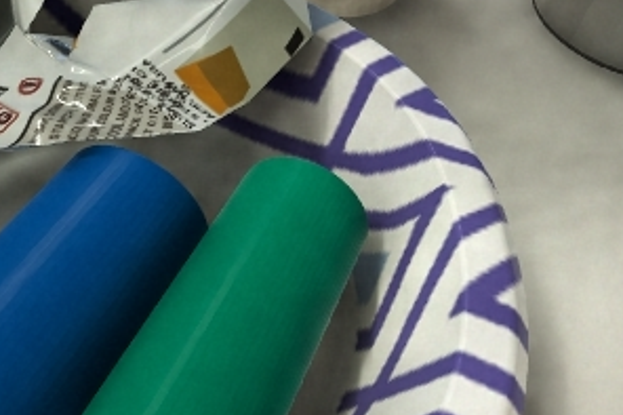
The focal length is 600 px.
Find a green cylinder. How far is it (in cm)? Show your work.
Position in the image: (270, 291)
Edges: (170, 286), (305, 375)
Span in the image = √((305 - 170)² + (375 - 286)²) = 162 px
True span ≈ 2.7 cm
Distance from the camera = focal length × true span / span in the image = 600 × 2.7 / 162 = 10.0 cm
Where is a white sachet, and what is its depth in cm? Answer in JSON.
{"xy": [190, 70], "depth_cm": 11.5}
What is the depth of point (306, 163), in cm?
11.4
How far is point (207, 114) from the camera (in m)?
0.11
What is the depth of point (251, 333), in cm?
9.2
